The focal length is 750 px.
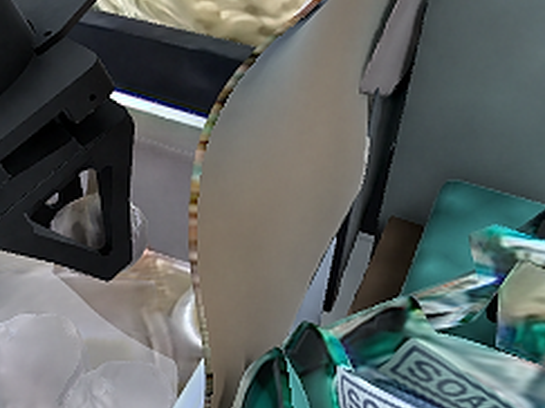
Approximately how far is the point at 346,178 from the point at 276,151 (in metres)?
0.11

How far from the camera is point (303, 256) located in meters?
0.28

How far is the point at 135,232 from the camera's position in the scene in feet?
1.01

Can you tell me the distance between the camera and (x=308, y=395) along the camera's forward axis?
0.20 meters

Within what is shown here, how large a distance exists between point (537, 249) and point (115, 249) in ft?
0.50

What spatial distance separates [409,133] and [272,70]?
0.766 ft

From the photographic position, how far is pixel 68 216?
30.7 centimetres

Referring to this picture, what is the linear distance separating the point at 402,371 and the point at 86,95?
122 millimetres

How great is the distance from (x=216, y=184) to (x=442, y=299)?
8.9 cm

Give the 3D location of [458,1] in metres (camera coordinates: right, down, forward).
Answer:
(0.089, -0.098, 0.370)

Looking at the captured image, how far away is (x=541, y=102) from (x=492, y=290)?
6.66 inches

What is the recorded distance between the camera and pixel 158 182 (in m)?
0.41

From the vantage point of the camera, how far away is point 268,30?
0.49 metres

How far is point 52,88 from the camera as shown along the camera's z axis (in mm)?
228

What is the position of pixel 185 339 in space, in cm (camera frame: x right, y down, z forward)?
(-4.5, 6.8, 38.5)

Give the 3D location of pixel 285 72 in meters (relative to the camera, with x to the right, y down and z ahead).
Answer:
(0.004, -0.038, 0.218)

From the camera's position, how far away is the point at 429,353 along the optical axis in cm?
20.6

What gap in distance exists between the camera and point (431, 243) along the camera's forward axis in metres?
0.37
